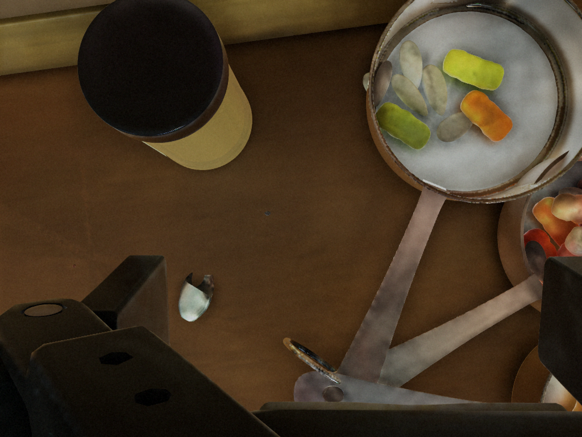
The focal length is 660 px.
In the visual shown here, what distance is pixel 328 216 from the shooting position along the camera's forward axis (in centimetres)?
27.8

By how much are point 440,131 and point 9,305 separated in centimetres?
19.6

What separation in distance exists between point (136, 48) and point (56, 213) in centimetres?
11.5

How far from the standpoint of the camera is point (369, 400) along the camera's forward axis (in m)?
0.23

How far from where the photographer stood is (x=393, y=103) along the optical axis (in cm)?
26.6

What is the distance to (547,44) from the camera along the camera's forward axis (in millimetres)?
265

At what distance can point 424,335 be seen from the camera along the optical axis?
9.33 inches

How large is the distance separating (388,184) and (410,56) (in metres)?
0.05

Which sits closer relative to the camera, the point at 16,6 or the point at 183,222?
the point at 16,6

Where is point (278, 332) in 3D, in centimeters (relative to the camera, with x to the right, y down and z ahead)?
(-0.5, 4.8, 27.6)

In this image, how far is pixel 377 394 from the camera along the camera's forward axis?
0.23m

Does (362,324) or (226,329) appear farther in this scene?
(226,329)

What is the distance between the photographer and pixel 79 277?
28.3cm

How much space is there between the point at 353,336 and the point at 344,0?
5.30 inches

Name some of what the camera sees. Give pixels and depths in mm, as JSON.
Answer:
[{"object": "orange jelly sweet", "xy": [473, 102], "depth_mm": 261}, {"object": "green jelly sweet", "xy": [409, 135], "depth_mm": 264}, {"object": "small white scrap", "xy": [192, 300], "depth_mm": 275}, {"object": "pumpkin seed", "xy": [456, 128], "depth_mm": 267}]

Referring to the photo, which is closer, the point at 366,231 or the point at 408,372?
the point at 408,372

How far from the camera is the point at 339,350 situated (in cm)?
27.5

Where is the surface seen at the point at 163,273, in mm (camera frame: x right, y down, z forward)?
(-24, 10, 126)
